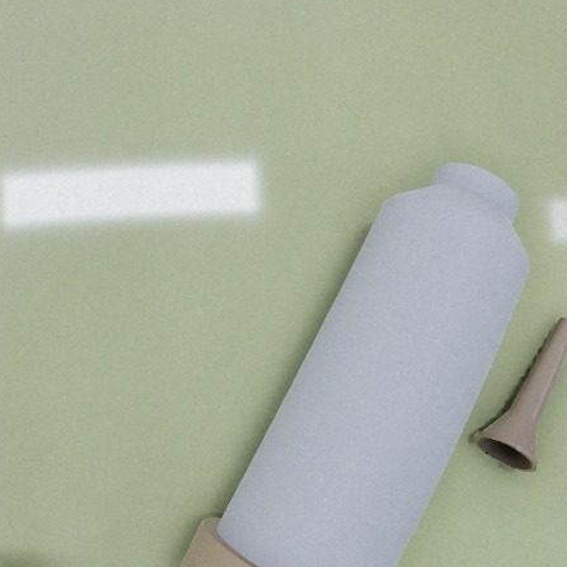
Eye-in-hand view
1. So how far away from us is the spot at pixel (328, 273) in this picture?
A) 18.6 cm
B) 26.8 cm
A
2. Give an estimate of the distance between the spot at pixel (410, 253) and the spot at pixel (494, 152).
A) 23.0 cm
B) 13.3 cm
C) 39.8 cm
D) 7.7 cm
D
3. depth of the spot at pixel (329, 76)
A) 19.0 cm
B) 10.4 cm
A
